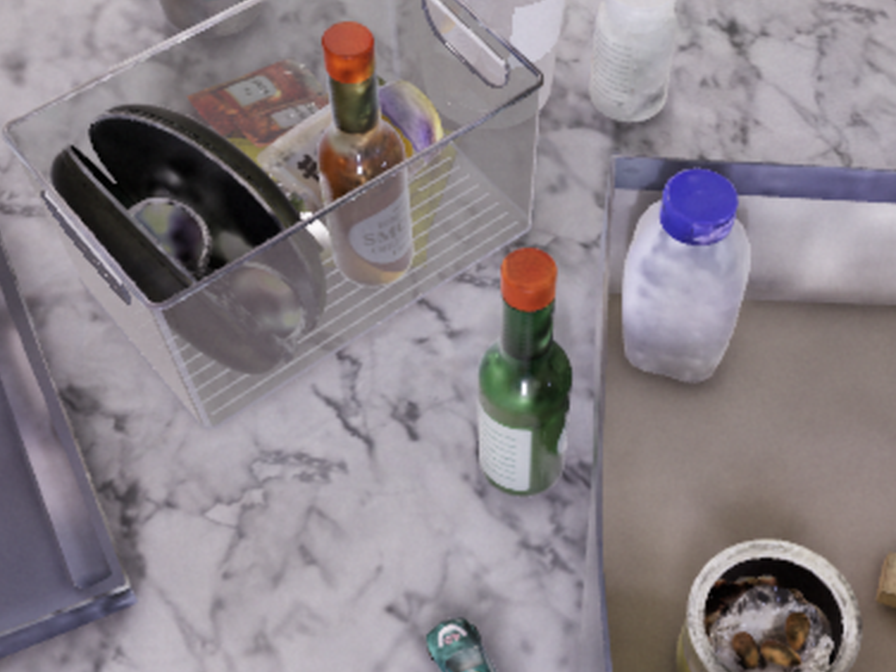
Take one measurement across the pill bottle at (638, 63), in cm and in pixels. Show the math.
Actual size ~ 5.1 cm
Opposite edges: (591, 59), (669, 67)
Size in pixels = sqrt((669 - 591)**2 + (67 - 59)**2) = 78 px
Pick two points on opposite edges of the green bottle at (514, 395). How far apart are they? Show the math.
Actual size ~ 4.8 cm
Opposite edges: (476, 395), (569, 395)
Size in pixels = 569 - 476 = 93 px
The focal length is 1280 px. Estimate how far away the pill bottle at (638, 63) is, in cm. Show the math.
Depth = focal length * actual size / size in pixels = 1280 * 5.1 / 78 = 83.7 cm
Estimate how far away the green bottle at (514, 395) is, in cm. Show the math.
Depth = focal length * actual size / size in pixels = 1280 * 4.8 / 93 = 66.1 cm
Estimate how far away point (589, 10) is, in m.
0.93
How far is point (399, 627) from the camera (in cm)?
68.6
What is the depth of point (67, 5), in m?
0.90
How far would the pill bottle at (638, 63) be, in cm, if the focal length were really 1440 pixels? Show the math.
Depth = focal length * actual size / size in pixels = 1440 * 5.1 / 78 = 94.2 cm
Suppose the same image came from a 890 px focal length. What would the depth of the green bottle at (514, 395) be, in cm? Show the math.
Depth = focal length * actual size / size in pixels = 890 * 4.8 / 93 = 45.9 cm
